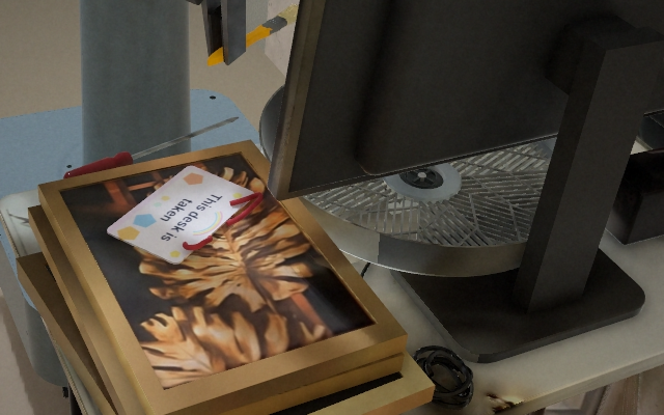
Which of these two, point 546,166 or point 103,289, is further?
point 546,166

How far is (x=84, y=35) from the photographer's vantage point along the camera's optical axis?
1.48 m

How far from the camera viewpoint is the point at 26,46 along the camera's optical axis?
2.71 metres

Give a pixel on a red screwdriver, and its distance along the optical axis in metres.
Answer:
(102, 166), 1.095 metres

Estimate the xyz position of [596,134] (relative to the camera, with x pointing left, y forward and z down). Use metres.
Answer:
(-0.230, 0.861, -0.064)

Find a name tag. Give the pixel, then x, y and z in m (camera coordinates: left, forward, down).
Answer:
[185,228], at (0.135, 0.907, 0.019)

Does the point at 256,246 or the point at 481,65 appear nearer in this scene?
the point at 481,65

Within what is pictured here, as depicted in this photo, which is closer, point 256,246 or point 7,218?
point 256,246

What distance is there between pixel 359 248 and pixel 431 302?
0.09 meters

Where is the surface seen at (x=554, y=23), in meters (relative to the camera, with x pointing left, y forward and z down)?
(-0.189, 0.838, -0.156)

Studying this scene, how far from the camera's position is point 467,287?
39.46 inches

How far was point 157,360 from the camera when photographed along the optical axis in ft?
2.56

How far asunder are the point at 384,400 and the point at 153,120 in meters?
0.84

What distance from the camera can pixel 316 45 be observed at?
76.4 centimetres

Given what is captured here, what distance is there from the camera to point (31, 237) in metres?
1.02

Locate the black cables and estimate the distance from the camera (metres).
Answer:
(455,364), 0.896 metres

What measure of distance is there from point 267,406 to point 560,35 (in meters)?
0.40

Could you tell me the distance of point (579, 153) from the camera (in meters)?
0.86

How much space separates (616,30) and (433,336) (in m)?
0.33

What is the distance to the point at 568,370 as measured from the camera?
94.1cm
